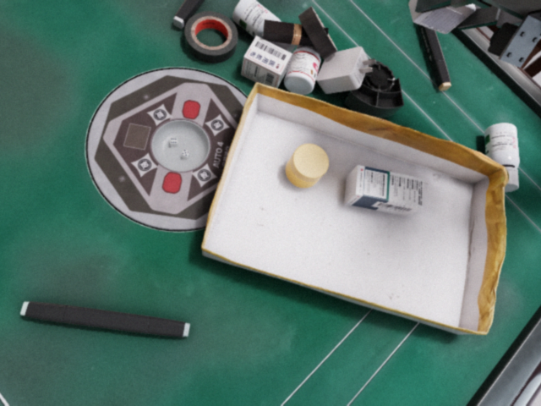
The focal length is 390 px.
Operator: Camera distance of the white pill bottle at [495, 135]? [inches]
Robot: 18.9
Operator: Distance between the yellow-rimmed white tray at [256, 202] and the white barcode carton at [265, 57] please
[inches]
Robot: 6.5
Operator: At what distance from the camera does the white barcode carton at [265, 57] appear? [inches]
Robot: 17.7
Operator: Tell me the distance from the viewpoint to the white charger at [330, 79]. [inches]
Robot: 18.1
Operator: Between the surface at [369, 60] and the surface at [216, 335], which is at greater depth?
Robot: surface at [369, 60]
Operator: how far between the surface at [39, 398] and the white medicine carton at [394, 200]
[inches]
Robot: 15.1
